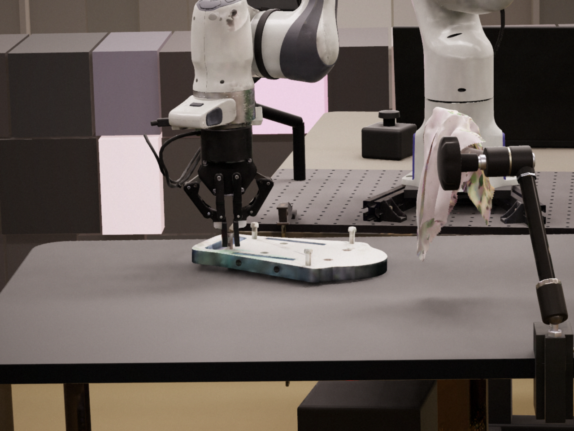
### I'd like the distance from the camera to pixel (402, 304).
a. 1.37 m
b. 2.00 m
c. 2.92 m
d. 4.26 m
c.

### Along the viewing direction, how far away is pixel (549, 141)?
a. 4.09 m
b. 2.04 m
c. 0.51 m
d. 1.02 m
a.

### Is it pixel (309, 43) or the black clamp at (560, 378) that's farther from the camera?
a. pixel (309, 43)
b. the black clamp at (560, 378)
a.

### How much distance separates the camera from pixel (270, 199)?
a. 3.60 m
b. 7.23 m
a.

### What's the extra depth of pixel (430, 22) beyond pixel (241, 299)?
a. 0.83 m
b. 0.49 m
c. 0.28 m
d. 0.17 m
b.

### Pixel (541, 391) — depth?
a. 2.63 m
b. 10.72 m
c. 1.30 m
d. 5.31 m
a.

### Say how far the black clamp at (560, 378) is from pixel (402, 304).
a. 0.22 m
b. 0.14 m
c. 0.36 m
c.

